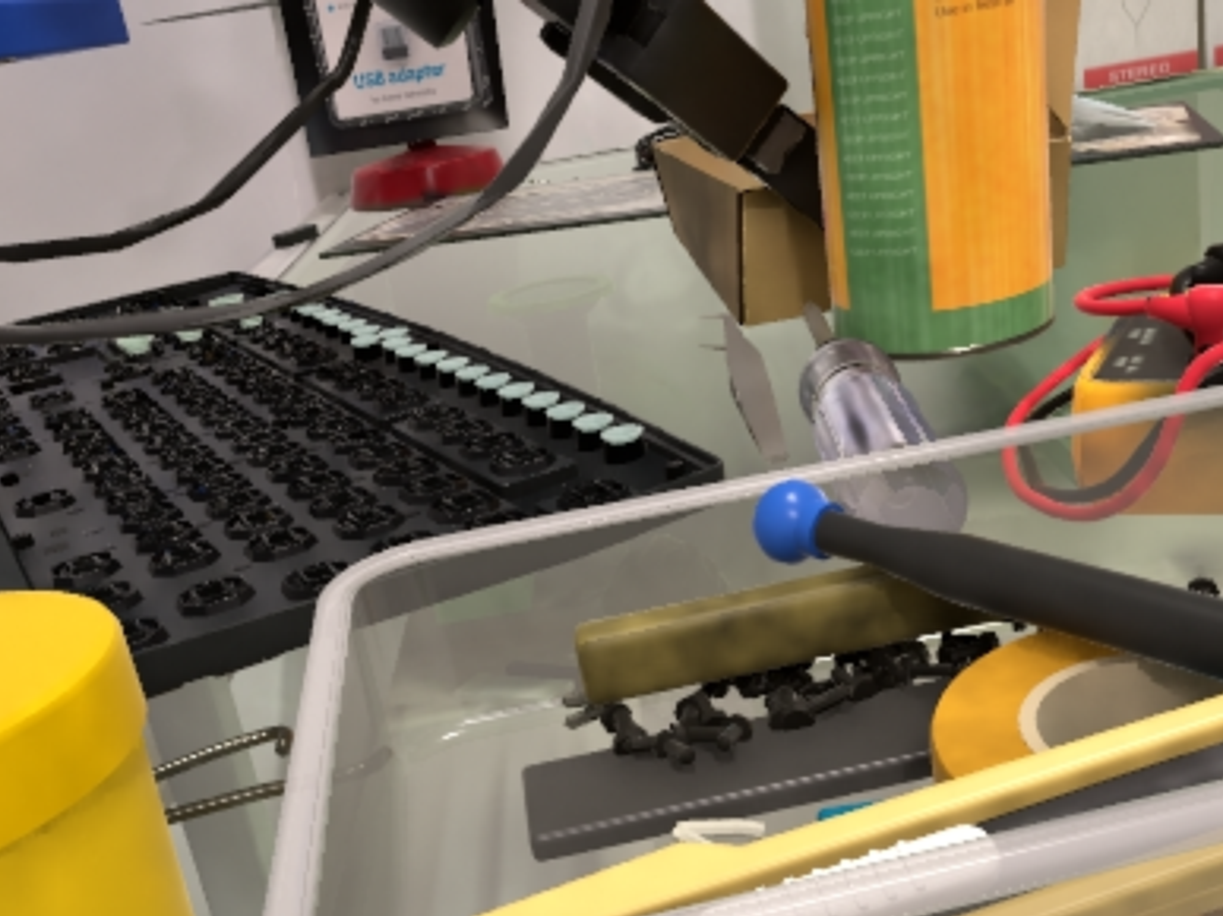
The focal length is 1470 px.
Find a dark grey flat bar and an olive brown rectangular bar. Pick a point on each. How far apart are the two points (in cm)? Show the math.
Dark grey flat bar: at (557, 803), depth ≈ 20.3 cm
Olive brown rectangular bar: at (763, 630), depth ≈ 22.1 cm
Offset across the image ≈ 3.8 cm
Depth offset = 22.1 - 20.3 = 1.8 cm
Total distance = √(offset across the image² + depth offset²) = √(3.8² + 1.8²) = 4.2 cm
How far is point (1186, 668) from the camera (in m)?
0.18
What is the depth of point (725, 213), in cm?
48.8
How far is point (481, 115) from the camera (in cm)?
88.8
